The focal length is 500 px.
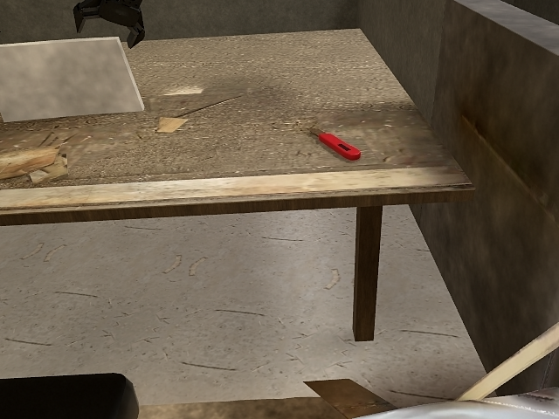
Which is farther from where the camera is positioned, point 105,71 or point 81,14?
point 105,71

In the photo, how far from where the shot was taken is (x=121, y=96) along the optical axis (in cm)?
119.5

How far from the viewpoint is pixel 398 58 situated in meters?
2.129

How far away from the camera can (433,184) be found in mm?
833

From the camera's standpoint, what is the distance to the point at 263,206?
2.735ft

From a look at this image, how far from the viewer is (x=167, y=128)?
43.54 inches

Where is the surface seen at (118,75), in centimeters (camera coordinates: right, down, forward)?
(-37.7, -31.4, 116.8)

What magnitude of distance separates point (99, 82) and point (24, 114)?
7.92 inches

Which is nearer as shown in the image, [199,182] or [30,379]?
[199,182]

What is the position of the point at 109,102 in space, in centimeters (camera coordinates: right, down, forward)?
(-40.8, -25.7, 119.9)

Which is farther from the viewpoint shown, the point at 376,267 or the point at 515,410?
the point at 376,267

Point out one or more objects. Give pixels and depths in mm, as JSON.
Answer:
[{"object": "wood scrap", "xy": [36, 177], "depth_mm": 932}, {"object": "whitish-grey slab", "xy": [74, 72], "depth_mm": 1155}, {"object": "pale wood strip", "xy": [156, 193], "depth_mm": 857}, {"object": "red utility knife", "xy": [352, 151], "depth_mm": 934}]

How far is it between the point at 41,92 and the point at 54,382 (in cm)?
66.5

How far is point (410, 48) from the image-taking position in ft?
6.366

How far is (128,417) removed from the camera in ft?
3.526

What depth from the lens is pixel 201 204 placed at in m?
0.830

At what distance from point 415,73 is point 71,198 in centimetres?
143.6

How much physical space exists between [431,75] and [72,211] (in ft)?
4.245
